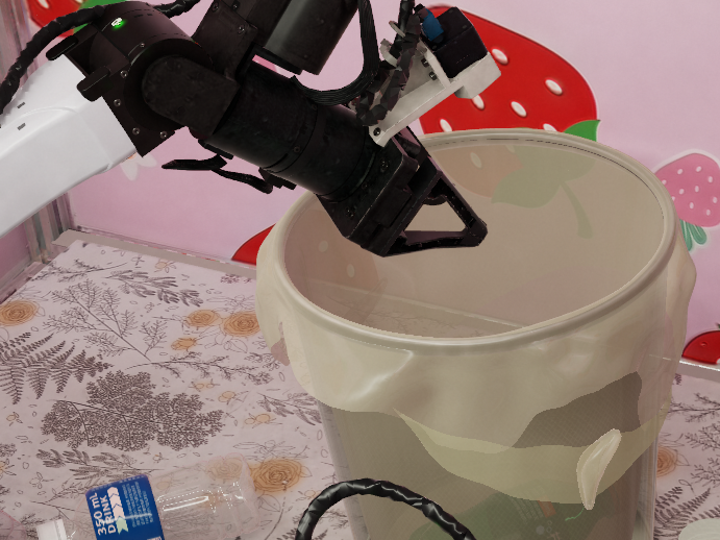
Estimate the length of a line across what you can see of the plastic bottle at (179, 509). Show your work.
Real size ≈ 14.1 cm
Edges: (67, 537), (254, 491)
Apparent size = √((254 − 67)² + (537 − 491)²) = 193 px
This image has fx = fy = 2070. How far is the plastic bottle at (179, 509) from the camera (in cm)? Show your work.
Distance = focal length × real size ÷ apparent size = 2070 × 14.1 ÷ 193 = 151.2 cm
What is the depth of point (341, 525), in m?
1.56
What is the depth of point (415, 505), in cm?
110.4
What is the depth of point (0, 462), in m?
1.68
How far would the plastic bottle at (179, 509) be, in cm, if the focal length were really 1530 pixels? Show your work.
Distance = focal length × real size ÷ apparent size = 1530 × 14.1 ÷ 193 = 111.8 cm
